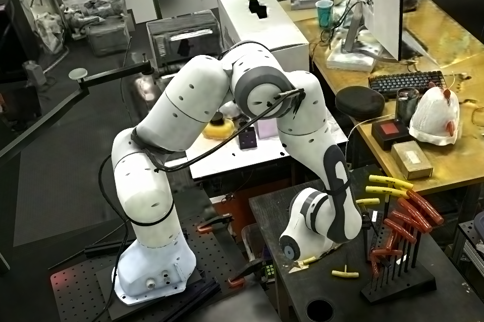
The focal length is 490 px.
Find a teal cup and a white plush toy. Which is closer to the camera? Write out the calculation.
Teal cup: at (325, 17), depth ≈ 260.1 cm
White plush toy: at (443, 112), depth ≈ 173.3 cm
Compare the depths: 173.3 < 260.1
Closer to the camera: white plush toy
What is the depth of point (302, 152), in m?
1.063
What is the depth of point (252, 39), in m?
2.003
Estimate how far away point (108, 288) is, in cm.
128.2
